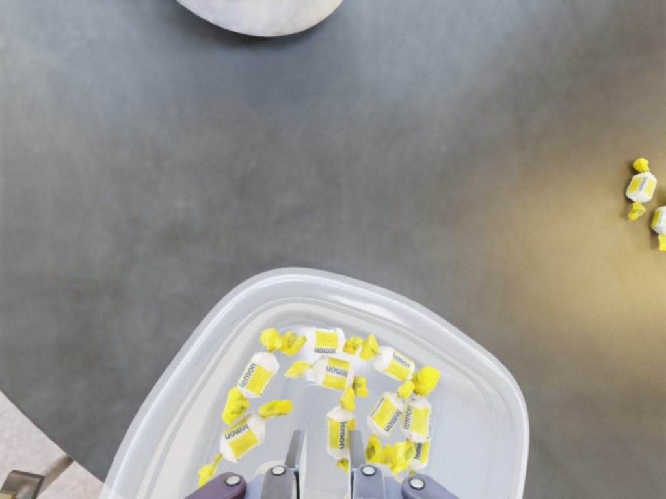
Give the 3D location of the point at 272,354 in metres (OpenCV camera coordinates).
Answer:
(-0.034, 0.059, 0.169)

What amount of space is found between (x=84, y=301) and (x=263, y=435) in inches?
4.65

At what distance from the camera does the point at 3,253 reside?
6.06 inches

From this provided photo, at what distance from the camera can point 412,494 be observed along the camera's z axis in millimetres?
110

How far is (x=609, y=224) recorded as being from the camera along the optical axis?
244 mm

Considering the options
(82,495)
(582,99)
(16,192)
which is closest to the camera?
(16,192)

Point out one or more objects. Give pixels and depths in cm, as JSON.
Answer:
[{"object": "sweet", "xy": [339, 420], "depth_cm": 16.8}]

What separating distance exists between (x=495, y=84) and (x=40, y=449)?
1168 mm

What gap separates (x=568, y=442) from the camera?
0.21 meters

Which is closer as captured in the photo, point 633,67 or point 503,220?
point 503,220

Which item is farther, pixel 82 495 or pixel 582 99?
pixel 82 495

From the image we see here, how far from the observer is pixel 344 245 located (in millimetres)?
194

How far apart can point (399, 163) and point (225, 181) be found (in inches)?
4.54

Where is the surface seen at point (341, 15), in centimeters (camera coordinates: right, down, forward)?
(0.6, -16.4, 21.2)

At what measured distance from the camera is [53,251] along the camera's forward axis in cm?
15.9

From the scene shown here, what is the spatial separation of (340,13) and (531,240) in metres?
0.21

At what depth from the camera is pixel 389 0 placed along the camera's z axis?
0.22m

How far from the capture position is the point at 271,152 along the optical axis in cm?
19.0
